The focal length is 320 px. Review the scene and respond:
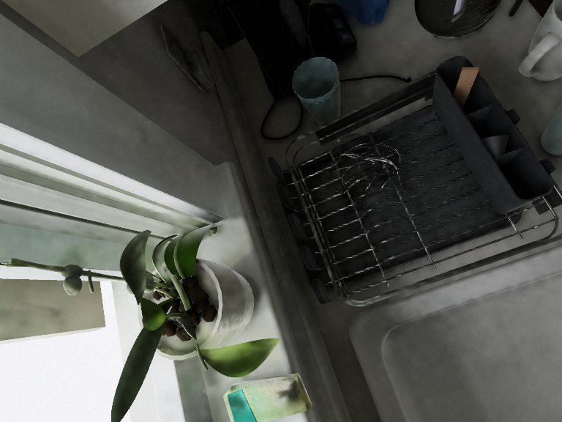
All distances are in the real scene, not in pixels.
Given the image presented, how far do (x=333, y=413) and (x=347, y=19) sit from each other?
2.727ft

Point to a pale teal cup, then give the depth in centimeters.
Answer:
[332,108], 63.0 centimeters

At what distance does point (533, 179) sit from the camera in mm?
466

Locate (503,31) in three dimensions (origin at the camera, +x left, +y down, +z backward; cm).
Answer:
(-45.1, -36.2, -64.5)

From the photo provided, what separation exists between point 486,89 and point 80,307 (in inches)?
26.42

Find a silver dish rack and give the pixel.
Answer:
(388, 100)

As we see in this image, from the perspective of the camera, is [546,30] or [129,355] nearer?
[129,355]

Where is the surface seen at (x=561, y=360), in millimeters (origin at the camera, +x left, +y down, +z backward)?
(-574, 305, -652)

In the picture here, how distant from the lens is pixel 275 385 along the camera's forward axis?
13.74 inches

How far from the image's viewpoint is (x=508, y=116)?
48.6 cm

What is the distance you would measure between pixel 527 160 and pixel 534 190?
0.049 metres

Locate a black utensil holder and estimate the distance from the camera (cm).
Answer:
(515,171), 50.1 cm

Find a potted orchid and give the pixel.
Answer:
(172, 320)

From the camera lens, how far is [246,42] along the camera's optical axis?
0.849 meters

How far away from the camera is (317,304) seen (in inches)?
25.15

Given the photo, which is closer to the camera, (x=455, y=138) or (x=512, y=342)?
(x=455, y=138)

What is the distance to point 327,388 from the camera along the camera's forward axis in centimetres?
53.9

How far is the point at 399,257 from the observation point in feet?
1.991

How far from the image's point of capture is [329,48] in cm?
71.2

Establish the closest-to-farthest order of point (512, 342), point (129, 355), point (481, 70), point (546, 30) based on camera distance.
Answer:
point (129, 355)
point (546, 30)
point (481, 70)
point (512, 342)

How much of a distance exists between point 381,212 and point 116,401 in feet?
1.744
